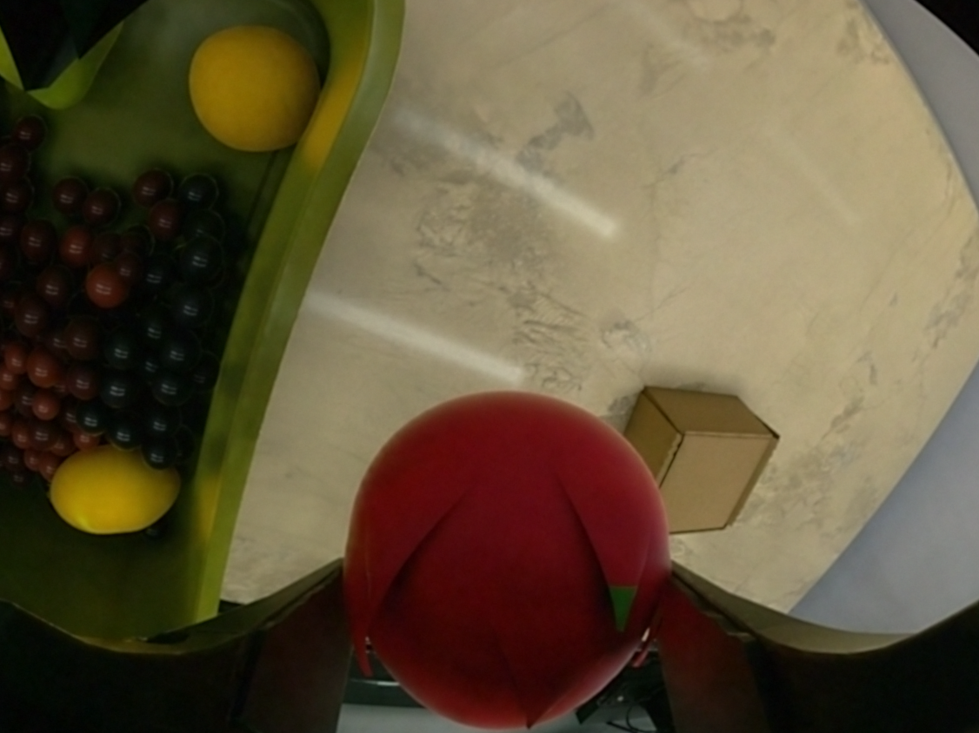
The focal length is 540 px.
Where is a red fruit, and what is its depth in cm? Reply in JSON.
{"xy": [489, 555], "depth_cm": 10.2}
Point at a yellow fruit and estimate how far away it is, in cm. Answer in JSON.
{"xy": [274, 99], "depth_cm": 18.1}
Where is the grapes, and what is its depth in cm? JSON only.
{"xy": [130, 274], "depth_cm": 20.2}
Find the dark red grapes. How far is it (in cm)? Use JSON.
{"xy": [13, 232], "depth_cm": 18.1}
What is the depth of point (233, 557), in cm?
38.9
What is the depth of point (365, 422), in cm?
36.5
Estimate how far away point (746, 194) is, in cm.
36.0
